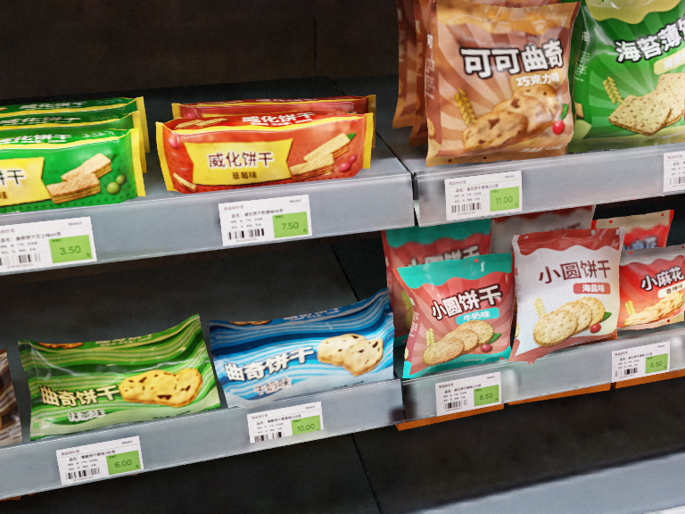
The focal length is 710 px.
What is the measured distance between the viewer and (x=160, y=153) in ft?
2.024

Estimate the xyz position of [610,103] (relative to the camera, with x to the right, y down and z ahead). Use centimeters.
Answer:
(26.1, -15.0, 69.2)

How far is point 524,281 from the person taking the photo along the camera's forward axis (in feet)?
2.616

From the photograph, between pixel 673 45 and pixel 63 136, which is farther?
pixel 673 45

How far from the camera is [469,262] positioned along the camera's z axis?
2.547ft

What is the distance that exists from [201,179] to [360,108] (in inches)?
7.00

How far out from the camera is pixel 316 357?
2.474 ft

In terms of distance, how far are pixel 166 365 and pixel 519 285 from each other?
1.292 feet

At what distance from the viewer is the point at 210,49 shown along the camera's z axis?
91.2cm

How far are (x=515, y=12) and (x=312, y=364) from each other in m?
0.402

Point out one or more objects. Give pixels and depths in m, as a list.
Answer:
- blue wavy-striped bag (356, 338): 0.765 m
- brown bag (499, 91): 0.656 m
- white bag (573, 261): 0.800 m
- green wafer pack (112, 153): 0.588 m
- green wavy-striped bag (61, 378): 0.722 m

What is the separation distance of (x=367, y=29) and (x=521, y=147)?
0.357 metres

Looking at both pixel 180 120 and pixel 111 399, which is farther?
pixel 111 399

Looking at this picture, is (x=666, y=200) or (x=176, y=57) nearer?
(x=176, y=57)

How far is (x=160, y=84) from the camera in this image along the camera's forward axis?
3.011 feet

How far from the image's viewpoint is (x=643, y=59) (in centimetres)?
67.5

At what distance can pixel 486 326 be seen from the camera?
0.789 m

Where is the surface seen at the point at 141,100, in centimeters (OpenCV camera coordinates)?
(-19.6, -15.2, 69.1)
